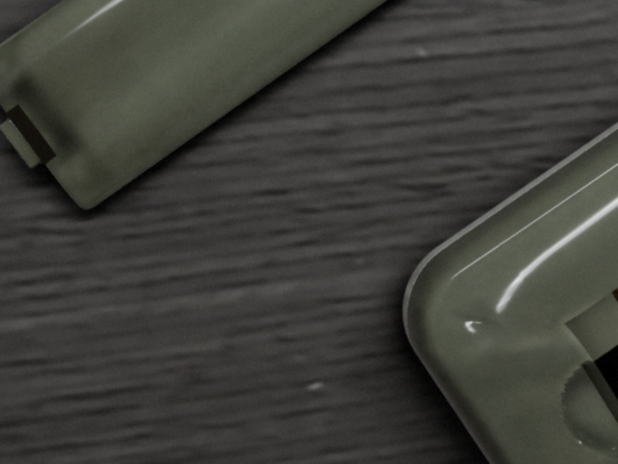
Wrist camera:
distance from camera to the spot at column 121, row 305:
12 centimetres
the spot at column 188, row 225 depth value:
12 centimetres
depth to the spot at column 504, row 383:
10 centimetres
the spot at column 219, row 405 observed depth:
12 centimetres
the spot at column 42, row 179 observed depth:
11 centimetres
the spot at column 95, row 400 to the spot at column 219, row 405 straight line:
2 centimetres
